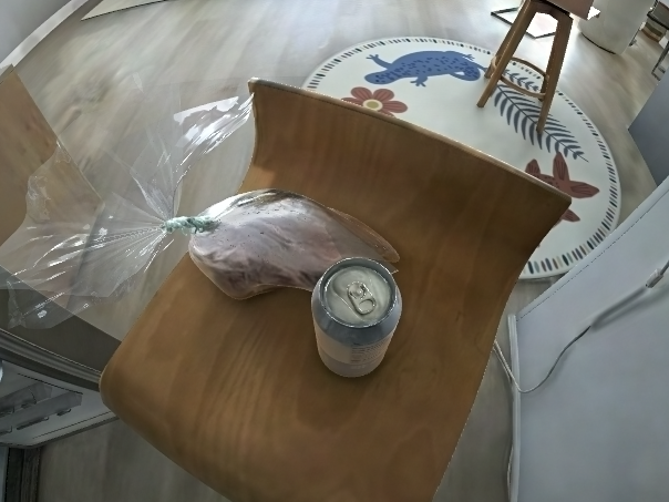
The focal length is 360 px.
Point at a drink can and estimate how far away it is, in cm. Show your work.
Location: (342, 328)
Edge pixels: (312, 316), (399, 316)
Span in the image = 399 - 312 = 87 px
Real span ≈ 6.1 cm
Depth = focal length · real span / span in the image = 360 · 6.1 / 87 = 25.2 cm
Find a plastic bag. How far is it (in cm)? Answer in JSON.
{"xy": [242, 244], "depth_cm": 29.7}
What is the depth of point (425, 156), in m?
0.321
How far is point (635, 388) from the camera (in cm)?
43.3
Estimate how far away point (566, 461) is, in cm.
57.8
